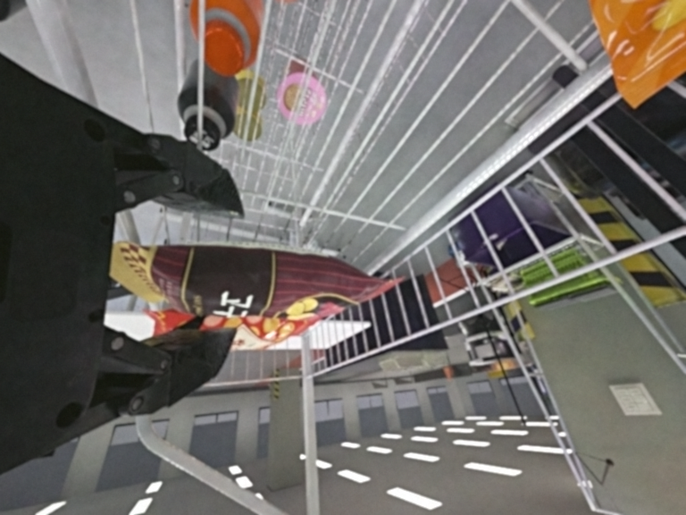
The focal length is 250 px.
1. Less than 0.1m between the lens and the white wire rack at (478, 176)?
No
2. Is it the case that point (121, 198) is closer to the camera than point (236, 223)?
Yes
3. Determine whether point (227, 11) or point (198, 345) is closer to the camera.
Point (198, 345).
4. Depth estimate for point (21, 456), please. Answer in meters.
The camera is 0.050m from point (21, 456).
5. how far behind point (399, 247), depth-wise, is point (264, 176)? Answer in meters.
0.947m.
